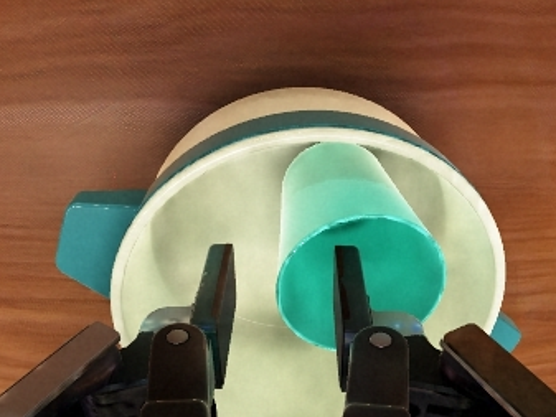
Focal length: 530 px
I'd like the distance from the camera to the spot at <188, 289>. Approximately 9 inches
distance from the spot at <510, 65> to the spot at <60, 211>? Approximately 7 inches
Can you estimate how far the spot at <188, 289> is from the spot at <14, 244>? Approximately 3 inches
